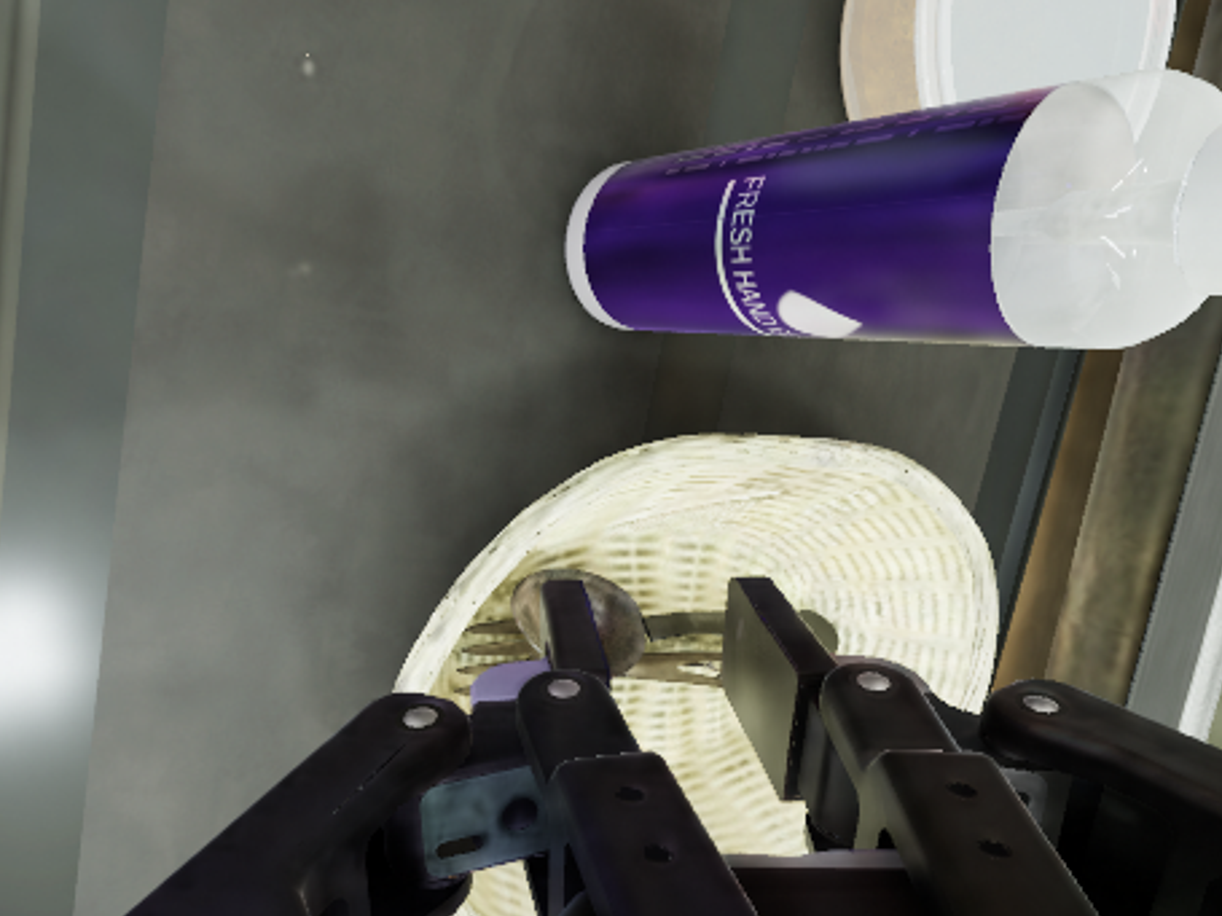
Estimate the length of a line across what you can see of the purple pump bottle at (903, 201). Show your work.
Actual span ≈ 4.6 cm
Opposite edges: (889, 115), (928, 340)
Span in the image = √((928 − 889)² + (340 − 115)²) = 228 px
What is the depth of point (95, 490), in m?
0.231
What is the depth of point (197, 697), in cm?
25.7
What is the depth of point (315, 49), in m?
0.232
